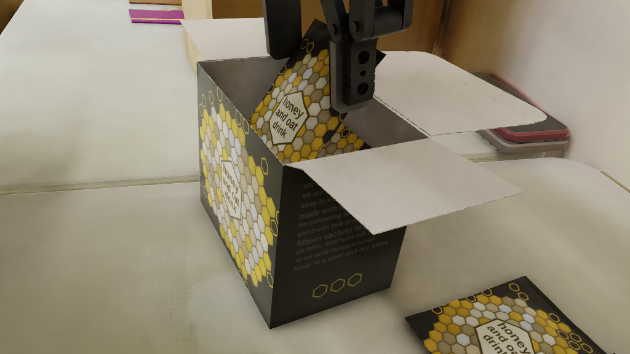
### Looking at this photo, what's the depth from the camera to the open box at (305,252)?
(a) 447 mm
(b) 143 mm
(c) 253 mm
c

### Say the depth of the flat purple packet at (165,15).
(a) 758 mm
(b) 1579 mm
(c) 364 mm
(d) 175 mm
a

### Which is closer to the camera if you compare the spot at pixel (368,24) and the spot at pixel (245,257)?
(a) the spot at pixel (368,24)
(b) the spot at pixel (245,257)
a

